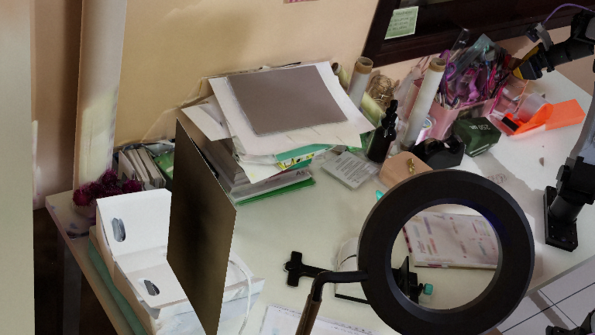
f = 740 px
the brown cardboard sheet at (x=271, y=91) depth = 154 centimetres
depth at pixel (x=512, y=274) = 75 centimetres
pixel (x=225, y=180) observed depth = 158 centimetres
closer to viewer pixel (x=404, y=269) vs pixel (x=197, y=199) = pixel (x=197, y=199)
closer one (pixel (x=392, y=291), pixel (x=487, y=263)) = pixel (x=392, y=291)
pixel (x=581, y=45) distance to camera = 191 centimetres
